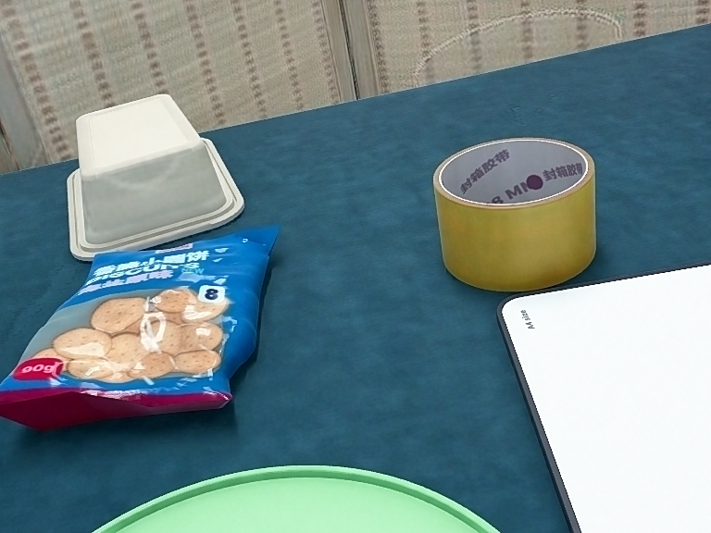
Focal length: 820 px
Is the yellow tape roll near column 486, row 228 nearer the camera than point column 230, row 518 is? no
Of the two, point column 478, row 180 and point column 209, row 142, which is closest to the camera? point column 478, row 180
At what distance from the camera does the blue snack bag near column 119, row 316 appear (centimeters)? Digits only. 42.2
